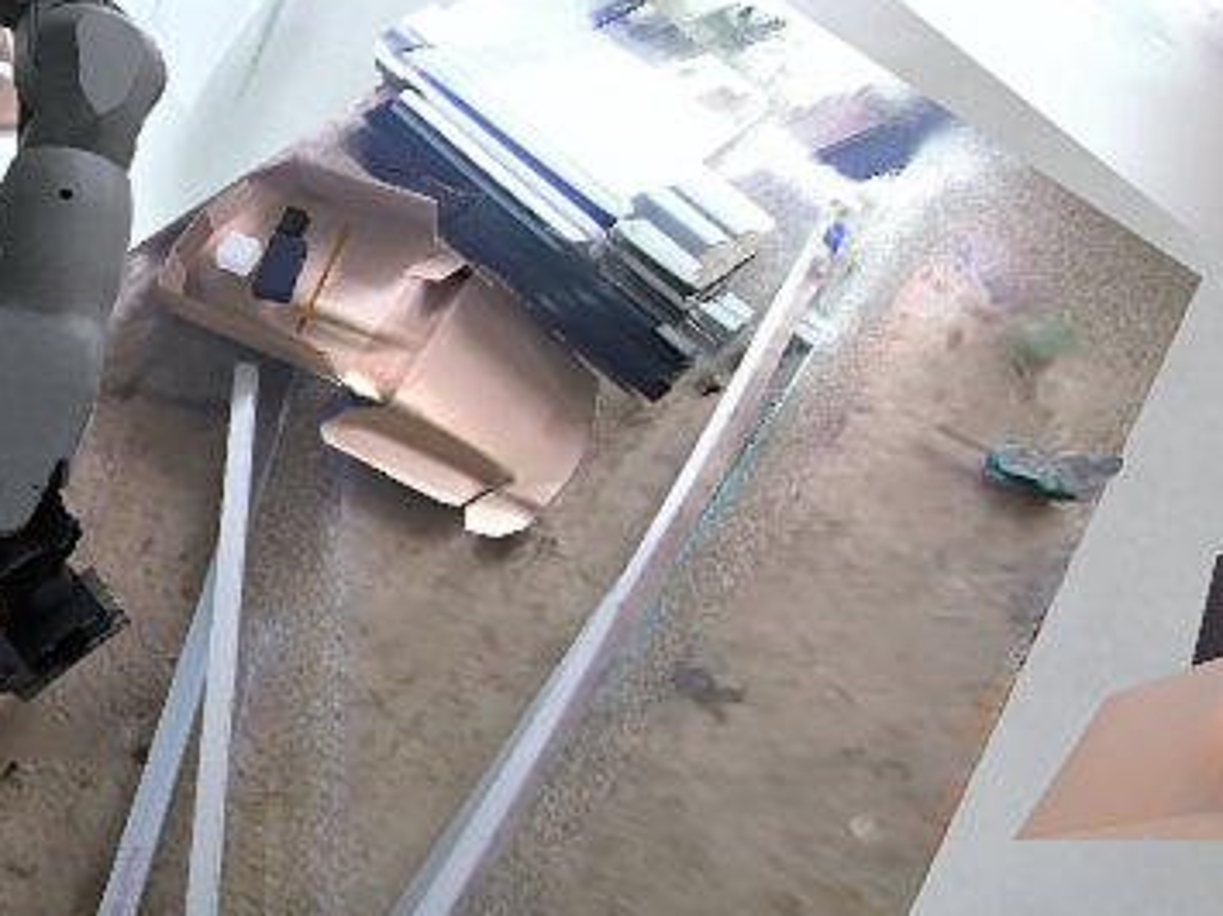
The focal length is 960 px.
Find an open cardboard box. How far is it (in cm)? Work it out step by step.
Location: (397, 346)
Endpoints: (225, 189), (568, 478)
Span in the image = √((568 − 225)² + (478 − 189)²) = 449 px
True span ≈ 60.0 cm
Depth = focal length × true span ÷ span in the image = 960 × 60.0 ÷ 449 = 128.3 cm
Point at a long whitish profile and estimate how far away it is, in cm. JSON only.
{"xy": [559, 707], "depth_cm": 100.7}
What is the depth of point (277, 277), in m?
1.235
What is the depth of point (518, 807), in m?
0.954
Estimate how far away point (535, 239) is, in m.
1.336
